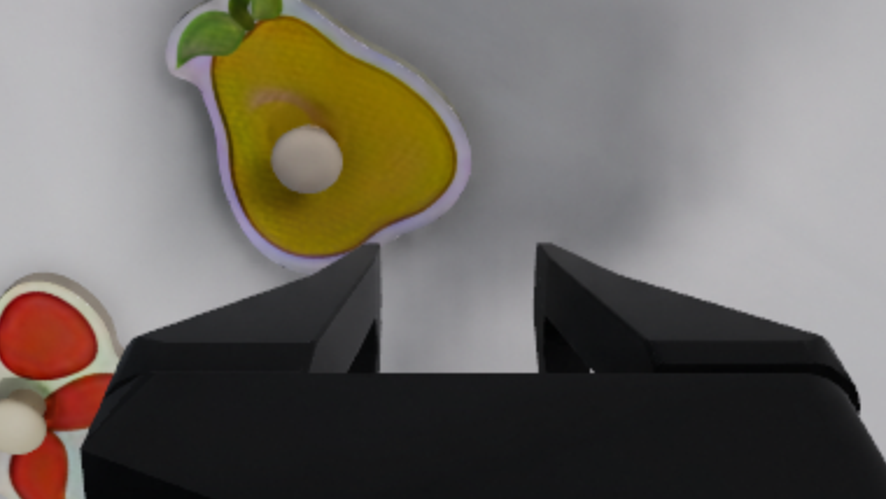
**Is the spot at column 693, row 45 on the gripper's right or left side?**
right

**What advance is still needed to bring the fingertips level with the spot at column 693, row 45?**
The spot at column 693, row 45: 3.2 cm.

